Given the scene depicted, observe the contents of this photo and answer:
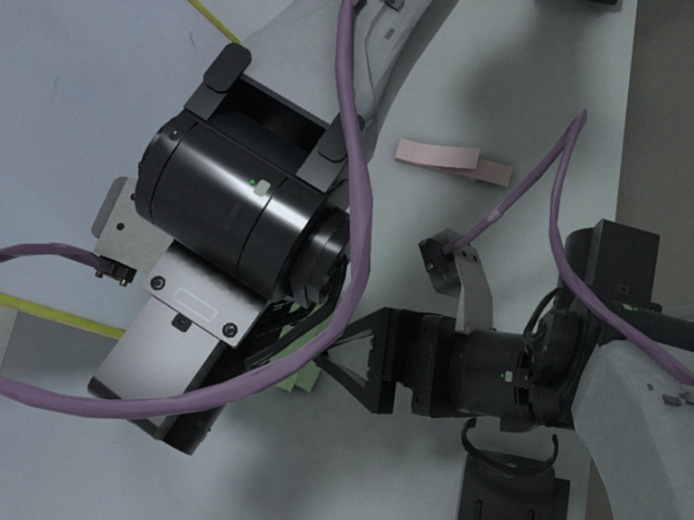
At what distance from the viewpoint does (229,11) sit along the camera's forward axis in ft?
2.379

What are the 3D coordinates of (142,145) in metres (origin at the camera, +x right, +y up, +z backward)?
(-0.157, 0.087, -0.568)

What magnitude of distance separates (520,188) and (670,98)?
1.200 m

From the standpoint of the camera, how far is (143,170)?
27.8 centimetres

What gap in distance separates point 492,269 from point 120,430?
34.9 cm

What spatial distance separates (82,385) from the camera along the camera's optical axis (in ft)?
2.088

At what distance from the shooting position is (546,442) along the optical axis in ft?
2.041

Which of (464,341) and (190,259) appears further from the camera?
(464,341)

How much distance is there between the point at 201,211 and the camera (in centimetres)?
27.5

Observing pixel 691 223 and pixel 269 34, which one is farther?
pixel 691 223

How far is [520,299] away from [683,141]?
1.015 meters

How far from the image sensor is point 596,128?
692mm

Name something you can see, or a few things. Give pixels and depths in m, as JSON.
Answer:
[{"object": "pink sticky note", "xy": [492, 169], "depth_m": 0.672}]

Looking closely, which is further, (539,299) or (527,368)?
(539,299)

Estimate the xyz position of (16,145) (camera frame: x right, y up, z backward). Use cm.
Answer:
(-20.9, 7.2, -47.1)

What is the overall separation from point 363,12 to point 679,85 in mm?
1417

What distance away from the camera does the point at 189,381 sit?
12.19 inches

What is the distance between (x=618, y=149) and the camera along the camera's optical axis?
0.687 meters
